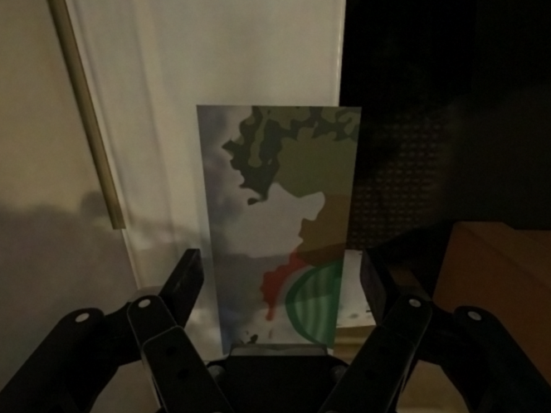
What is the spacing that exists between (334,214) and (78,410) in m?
0.124

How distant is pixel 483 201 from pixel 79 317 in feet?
3.205

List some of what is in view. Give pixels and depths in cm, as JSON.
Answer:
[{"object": "picture card", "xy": [301, 178], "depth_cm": 13.4}]

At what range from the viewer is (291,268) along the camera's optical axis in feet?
0.508

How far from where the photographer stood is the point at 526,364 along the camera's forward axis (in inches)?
2.83

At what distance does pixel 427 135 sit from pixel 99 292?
0.800 m

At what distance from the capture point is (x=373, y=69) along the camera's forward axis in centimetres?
65.5

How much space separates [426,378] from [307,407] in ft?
1.953

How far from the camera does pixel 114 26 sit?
116 millimetres

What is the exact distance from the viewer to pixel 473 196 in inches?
30.30

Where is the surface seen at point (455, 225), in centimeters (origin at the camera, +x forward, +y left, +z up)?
(75.4, -53.4, -5.8)

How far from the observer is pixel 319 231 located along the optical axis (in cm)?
14.5

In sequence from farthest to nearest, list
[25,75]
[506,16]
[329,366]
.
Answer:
[506,16] → [25,75] → [329,366]

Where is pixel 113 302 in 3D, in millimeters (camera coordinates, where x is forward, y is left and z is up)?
(156, 94, -56)

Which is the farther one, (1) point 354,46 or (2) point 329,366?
(1) point 354,46

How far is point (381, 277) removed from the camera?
11.3cm

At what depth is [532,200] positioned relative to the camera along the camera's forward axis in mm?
765

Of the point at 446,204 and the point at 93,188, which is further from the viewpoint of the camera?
the point at 446,204
